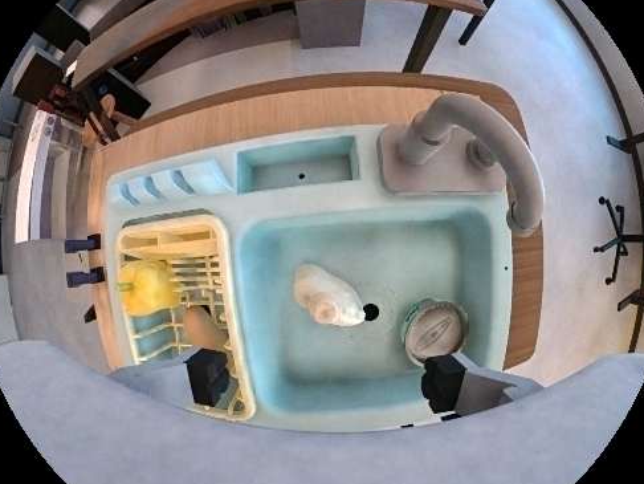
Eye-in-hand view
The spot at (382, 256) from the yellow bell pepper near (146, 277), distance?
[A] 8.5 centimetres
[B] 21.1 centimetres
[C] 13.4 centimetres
B
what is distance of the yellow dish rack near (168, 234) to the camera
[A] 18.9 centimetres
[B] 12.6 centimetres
A
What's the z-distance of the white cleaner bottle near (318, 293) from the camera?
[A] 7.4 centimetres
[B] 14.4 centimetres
B
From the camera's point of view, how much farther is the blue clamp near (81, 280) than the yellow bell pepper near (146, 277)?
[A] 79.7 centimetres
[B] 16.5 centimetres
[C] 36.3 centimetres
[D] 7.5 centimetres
D
